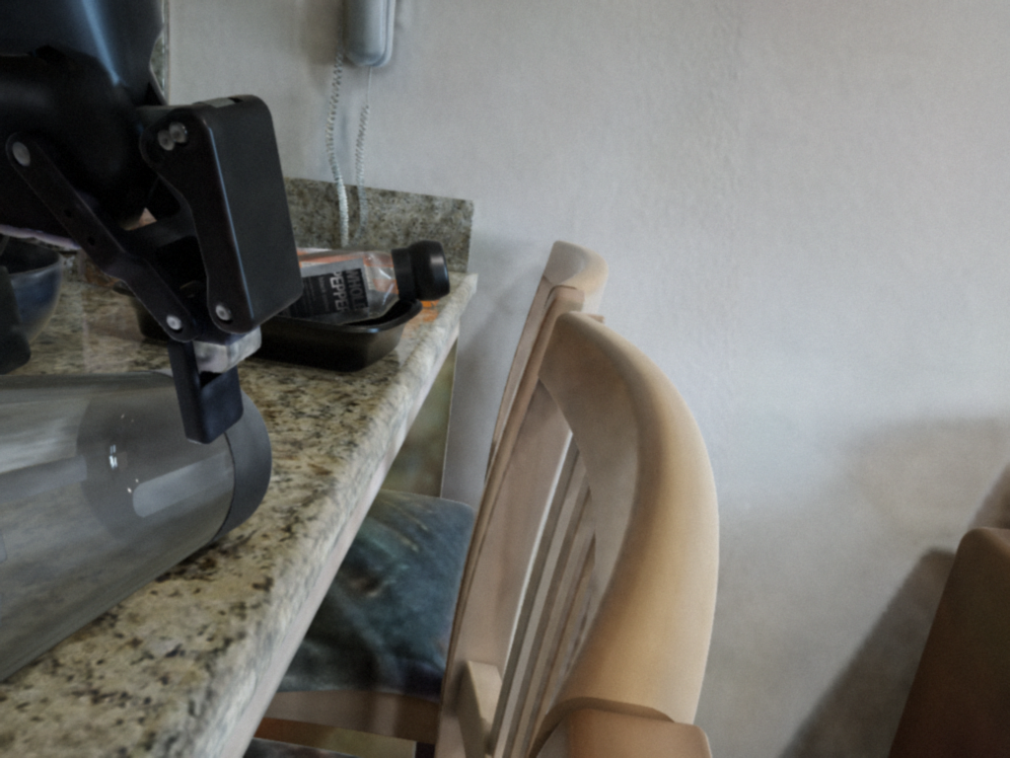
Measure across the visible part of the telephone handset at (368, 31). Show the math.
Real span ≈ 5.9 cm
Opposite edges: (341, 31), (385, 32)
Span in the image = sqrt((385 - 341)^2 + (32 - 31)^2) = 44 px
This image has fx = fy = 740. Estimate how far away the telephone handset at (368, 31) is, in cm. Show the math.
Distance from the camera = focal length * real span / span in the image = 740 * 5.9 / 44 = 99.2 cm
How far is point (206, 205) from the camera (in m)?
0.187
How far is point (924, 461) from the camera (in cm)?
117.7
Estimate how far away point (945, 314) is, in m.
1.110
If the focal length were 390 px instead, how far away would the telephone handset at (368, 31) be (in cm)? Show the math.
Distance from the camera = focal length * real span / span in the image = 390 * 5.9 / 44 = 52.3 cm
